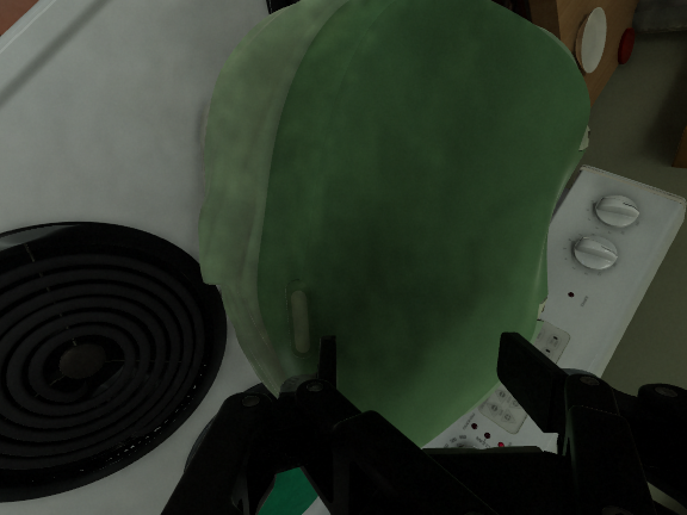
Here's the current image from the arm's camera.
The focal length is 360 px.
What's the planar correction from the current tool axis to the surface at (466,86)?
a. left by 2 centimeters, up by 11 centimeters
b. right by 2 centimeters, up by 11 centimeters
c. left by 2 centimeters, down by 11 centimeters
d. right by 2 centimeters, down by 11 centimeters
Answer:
b
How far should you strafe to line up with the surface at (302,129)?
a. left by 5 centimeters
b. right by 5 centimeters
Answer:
a
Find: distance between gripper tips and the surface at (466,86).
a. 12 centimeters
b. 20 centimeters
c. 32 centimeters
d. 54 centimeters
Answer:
a
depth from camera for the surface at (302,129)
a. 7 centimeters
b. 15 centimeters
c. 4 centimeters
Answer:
b
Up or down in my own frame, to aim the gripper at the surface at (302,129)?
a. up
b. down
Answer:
a
